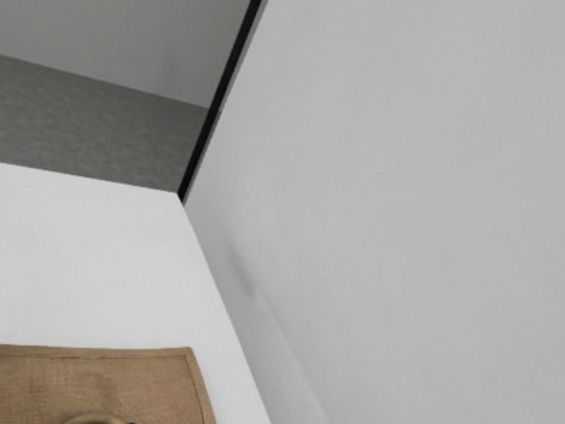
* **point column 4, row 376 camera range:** 56.2cm.
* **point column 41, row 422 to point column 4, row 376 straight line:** 7.9cm.
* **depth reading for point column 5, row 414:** 53.2cm.
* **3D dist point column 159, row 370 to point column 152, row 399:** 5.4cm.
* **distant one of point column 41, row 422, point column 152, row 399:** Point column 152, row 399.
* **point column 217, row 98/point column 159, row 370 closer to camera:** Point column 159, row 370.
